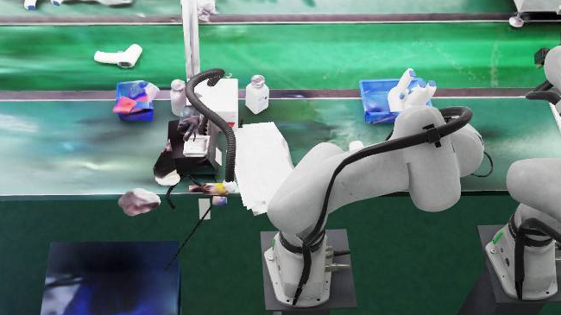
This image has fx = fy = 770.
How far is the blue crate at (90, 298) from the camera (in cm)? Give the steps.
True span ≈ 47.0 cm
Opposite edges: (41, 306), (182, 305)
Apparent span = √((182 − 41)² + (306 − 305)²) = 141 px
Distance from the camera = focal length × true span / apparent span = 770 × 47.0 / 141 = 256.7 cm
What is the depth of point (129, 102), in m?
2.330
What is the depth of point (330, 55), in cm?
259.3
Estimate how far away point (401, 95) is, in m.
2.360
